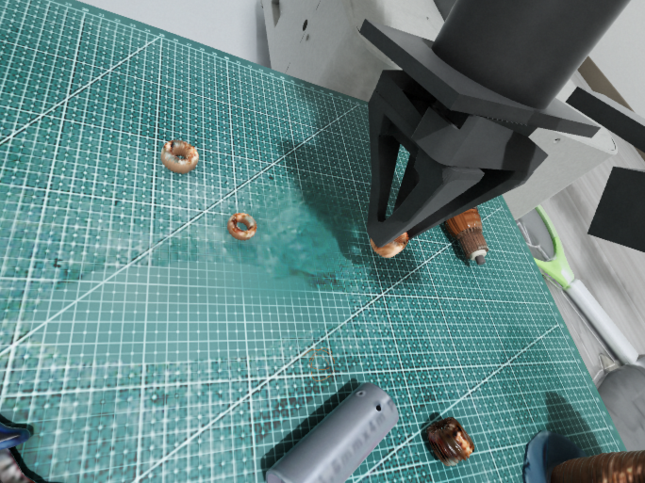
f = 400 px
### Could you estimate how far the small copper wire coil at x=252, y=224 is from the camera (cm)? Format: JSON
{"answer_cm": 24.0}

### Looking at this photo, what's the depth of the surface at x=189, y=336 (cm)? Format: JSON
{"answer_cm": 19.6}

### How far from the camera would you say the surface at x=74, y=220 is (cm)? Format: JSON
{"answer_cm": 19.8}

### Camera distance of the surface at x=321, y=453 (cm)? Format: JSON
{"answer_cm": 17.2}

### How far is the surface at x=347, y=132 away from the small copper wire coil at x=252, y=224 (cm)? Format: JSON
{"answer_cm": 15.3}

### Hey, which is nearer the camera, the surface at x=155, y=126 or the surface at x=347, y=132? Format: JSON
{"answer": "surface at x=155, y=126"}

